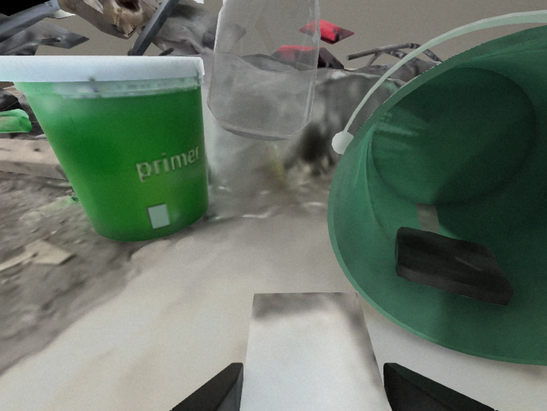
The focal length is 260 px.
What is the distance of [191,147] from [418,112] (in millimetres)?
271

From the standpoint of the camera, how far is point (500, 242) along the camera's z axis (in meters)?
0.229

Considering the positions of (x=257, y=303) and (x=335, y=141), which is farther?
(x=335, y=141)

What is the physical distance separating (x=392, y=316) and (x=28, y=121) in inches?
13.67

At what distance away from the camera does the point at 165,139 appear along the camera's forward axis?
0.938ft

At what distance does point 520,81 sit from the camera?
23.2 cm

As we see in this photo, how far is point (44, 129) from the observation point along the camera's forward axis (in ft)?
0.888

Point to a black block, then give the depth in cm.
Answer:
(446, 266), 19.3 cm

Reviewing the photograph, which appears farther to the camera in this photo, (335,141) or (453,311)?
(453,311)

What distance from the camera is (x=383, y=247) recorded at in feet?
0.749

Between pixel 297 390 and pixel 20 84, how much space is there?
13.22 inches

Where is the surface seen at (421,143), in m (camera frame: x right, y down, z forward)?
(0.174, -0.073, 0.297)

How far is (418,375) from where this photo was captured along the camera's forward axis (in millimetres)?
80

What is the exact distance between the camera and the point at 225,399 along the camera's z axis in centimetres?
6.8

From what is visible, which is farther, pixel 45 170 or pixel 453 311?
pixel 45 170

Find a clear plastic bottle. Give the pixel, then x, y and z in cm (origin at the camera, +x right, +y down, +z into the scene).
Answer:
[254,95], at (-2.0, -11.4, 26.2)

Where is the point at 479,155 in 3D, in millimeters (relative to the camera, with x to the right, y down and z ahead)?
(228, -56, 280)

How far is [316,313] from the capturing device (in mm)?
102

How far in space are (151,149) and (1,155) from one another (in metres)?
0.432
